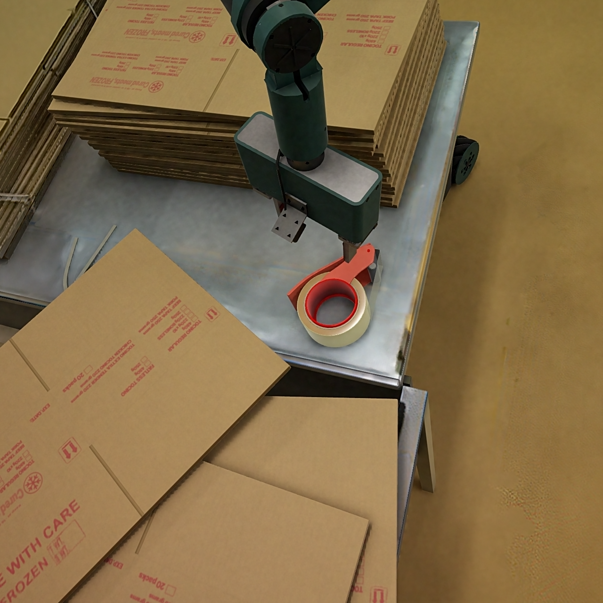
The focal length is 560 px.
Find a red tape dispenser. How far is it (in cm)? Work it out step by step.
Pixel: (360, 270)
Endpoints: (302, 324), (380, 281)
Apparent size = √((380 − 302)² + (324 − 281)²) = 89 px
True size ≈ 13.3 cm
Distance = focal length × true size / apparent size = 560 × 13.3 / 89 = 83.7 cm
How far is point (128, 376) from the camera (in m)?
0.773
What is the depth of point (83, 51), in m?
0.930
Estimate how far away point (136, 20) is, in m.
0.932
